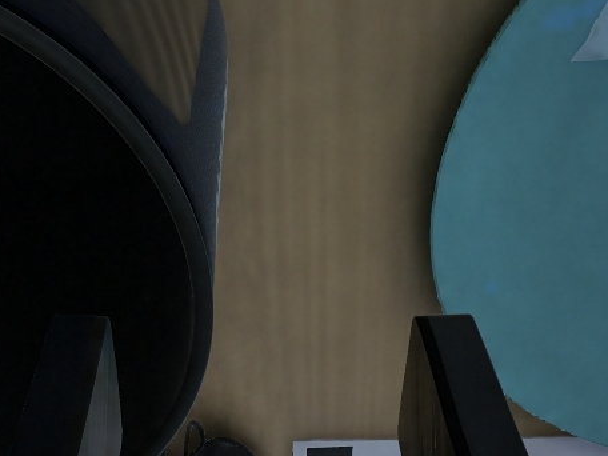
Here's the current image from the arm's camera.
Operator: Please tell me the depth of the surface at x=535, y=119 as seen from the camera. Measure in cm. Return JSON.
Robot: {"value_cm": 29.3}
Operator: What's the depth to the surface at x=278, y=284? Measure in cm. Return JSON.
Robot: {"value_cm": 33.0}
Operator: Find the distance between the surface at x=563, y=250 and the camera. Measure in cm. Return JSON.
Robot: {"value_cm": 32.6}
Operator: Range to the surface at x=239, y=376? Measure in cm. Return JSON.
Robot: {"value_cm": 35.2}
